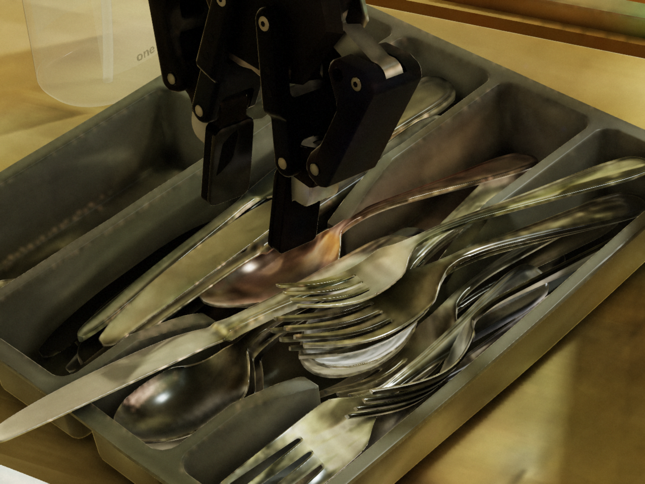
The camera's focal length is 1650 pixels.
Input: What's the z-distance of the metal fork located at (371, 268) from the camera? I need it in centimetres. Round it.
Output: Approximately 74 centimeters.
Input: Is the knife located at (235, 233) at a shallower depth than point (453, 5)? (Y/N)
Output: Y.
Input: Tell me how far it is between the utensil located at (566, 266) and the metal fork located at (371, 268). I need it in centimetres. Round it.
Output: Approximately 9 centimeters.
